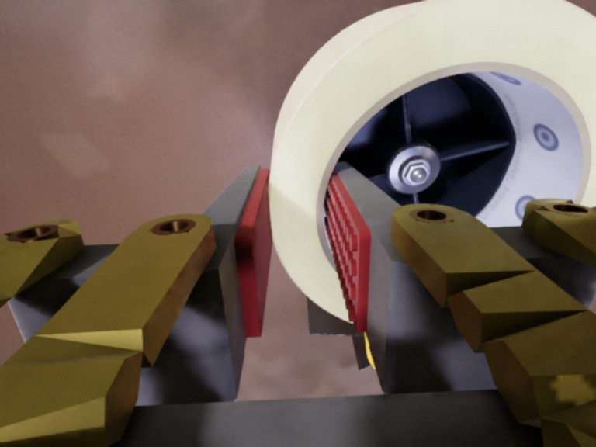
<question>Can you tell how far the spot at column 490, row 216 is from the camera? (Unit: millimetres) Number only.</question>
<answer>135</answer>
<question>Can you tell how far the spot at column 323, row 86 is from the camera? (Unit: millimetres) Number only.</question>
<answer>82</answer>
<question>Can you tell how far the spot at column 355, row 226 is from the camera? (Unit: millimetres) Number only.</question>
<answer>61</answer>
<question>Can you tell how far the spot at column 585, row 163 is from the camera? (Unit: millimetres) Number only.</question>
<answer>95</answer>
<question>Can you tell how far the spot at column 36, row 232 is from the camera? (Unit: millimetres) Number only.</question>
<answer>49</answer>
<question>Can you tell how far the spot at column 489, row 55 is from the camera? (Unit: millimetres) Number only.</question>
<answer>80</answer>
